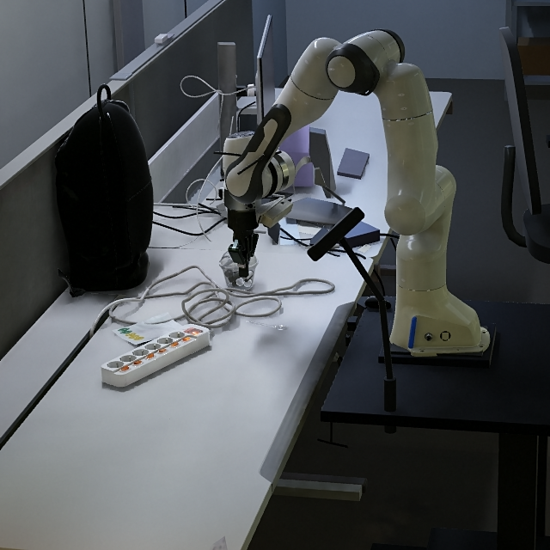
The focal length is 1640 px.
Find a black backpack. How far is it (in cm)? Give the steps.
Pixel: (100, 207)
Opposite edges: (101, 85), (107, 291)
Apparent size = √((107 − 101)² + (291 − 85)²) = 206 px
Real size ≈ 53.0 cm
Distance = focal length × real size ÷ apparent size = 1640 × 53.0 ÷ 206 = 421.9 cm
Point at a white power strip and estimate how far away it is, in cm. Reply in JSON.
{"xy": [187, 337], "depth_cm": 383.8}
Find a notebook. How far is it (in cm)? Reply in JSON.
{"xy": [351, 167], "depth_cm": 515.6}
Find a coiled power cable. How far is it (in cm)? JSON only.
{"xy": [192, 320], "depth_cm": 397.1}
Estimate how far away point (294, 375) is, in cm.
370.0
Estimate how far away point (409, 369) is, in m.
3.588
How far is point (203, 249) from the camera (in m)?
4.516
